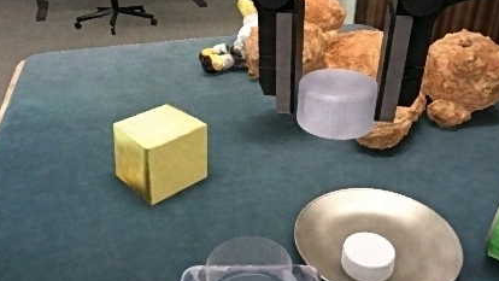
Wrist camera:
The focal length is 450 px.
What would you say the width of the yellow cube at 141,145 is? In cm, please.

Looks like 10.2 cm.

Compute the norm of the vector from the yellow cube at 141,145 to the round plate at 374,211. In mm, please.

It comes to 219 mm.

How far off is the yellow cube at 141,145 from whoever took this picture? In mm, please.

I'd estimate 401 mm.

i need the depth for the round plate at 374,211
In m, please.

About 0.409 m from the camera.

